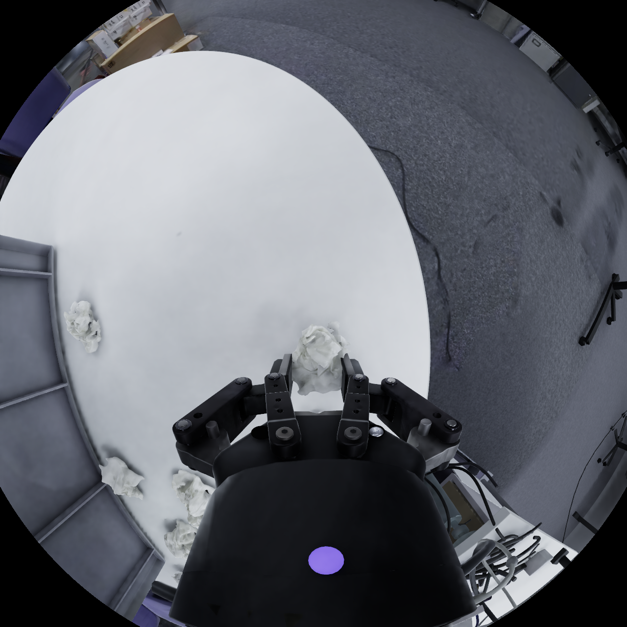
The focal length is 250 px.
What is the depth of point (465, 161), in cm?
92.9
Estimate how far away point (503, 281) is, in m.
0.937
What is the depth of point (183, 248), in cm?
22.0
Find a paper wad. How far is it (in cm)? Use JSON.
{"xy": [318, 362], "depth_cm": 15.6}
